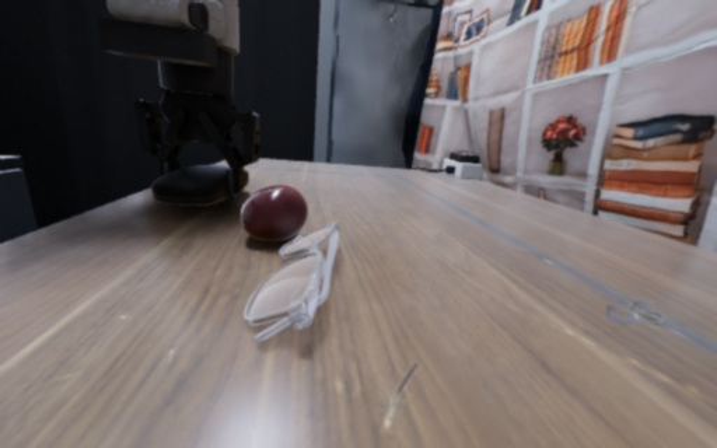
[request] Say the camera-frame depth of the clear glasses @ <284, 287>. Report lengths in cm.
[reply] 16.6 cm
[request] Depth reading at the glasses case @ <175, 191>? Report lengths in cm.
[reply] 31.1 cm
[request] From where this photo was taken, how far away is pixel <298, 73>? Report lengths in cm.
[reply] 188.9 cm
